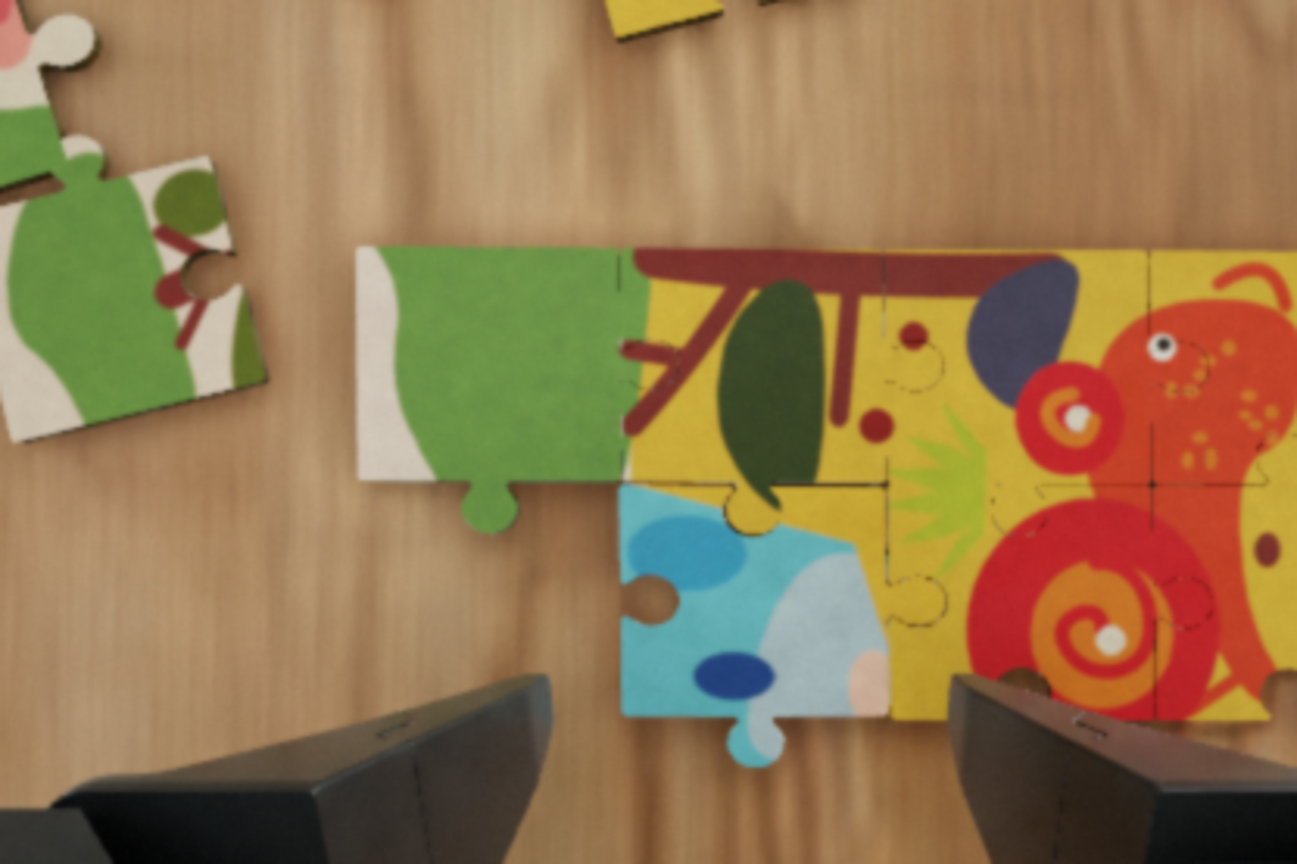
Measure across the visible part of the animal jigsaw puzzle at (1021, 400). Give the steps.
True size ≈ 9.1 cm
Edge pixels: (1021, 250), (1021, 667)
Size in pixels = 667 − 250 = 417 px
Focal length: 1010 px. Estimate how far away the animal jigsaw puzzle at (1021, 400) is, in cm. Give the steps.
Distance = focal length × true size / size in pixels = 1010 × 9.1 / 417 = 22.0 cm
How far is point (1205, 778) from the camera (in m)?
0.10
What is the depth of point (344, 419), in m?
0.22
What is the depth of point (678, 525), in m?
0.22
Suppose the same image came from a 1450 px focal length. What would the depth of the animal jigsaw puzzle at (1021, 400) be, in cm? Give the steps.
Distance = focal length × true size / size in pixels = 1450 × 9.1 / 417 = 31.6 cm
